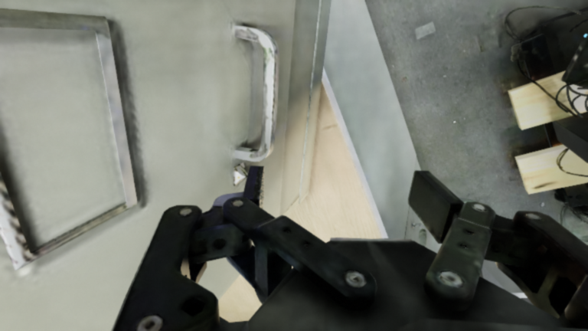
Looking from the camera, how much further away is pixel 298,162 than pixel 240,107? Close to 7.2 inches.
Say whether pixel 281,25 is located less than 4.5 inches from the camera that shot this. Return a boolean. false
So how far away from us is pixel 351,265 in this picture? 3.2 inches.
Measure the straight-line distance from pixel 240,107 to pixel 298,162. approx 7.6 inches
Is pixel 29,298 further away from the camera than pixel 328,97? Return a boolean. false
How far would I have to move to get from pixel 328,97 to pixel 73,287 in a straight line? roughly 13.9 inches
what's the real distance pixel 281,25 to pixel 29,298 My estimate is 9.2 inches.
